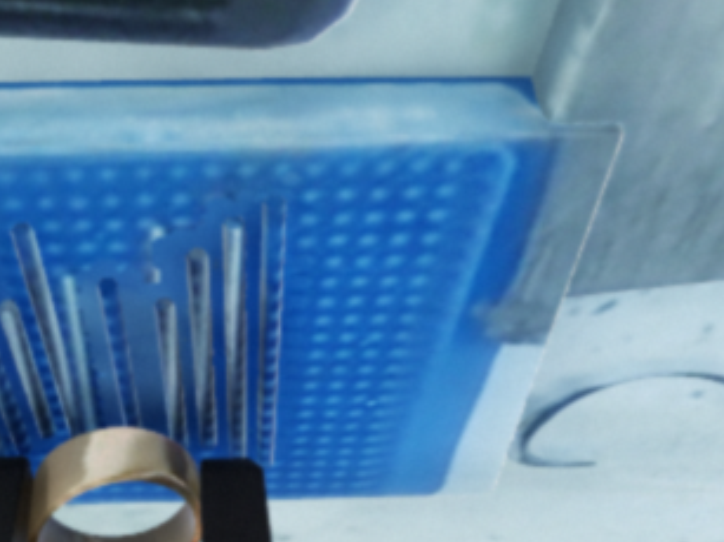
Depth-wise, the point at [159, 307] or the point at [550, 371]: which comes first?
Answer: The point at [159, 307]
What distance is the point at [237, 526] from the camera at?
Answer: 0.108 m
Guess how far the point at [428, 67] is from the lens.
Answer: 0.102 m
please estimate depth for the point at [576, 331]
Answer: 0.146 m
